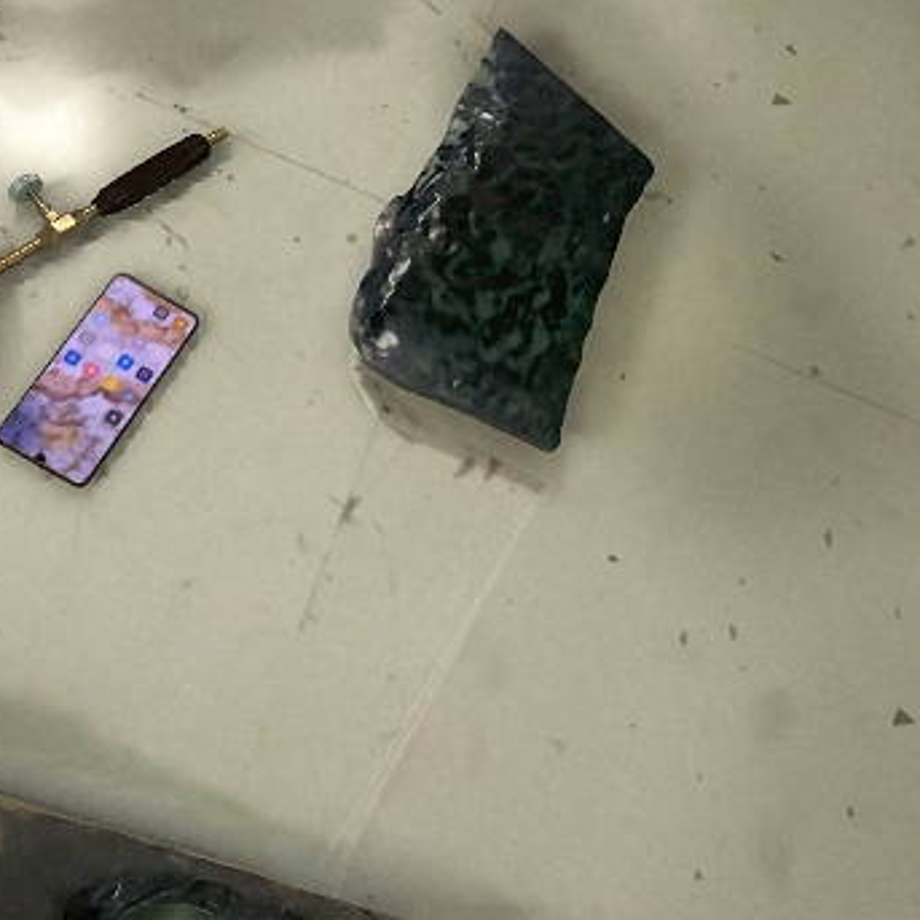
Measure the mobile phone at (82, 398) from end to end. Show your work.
Actual size ≈ 16.4 cm
Edges: (35, 466), (158, 292)
Apparent size = √((158 − 35)² + (466 − 292)²) = 213 px
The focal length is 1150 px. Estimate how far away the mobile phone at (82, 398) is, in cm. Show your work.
Distance = focal length × actual size / apparent size = 1150 × 16.4 / 213 = 88.5 cm
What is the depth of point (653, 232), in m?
1.070
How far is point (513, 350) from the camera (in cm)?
93.2
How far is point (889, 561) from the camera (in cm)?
101.9
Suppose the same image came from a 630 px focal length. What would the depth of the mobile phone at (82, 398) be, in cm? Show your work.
Distance = focal length × actual size / apparent size = 630 × 16.4 / 213 = 48.5 cm
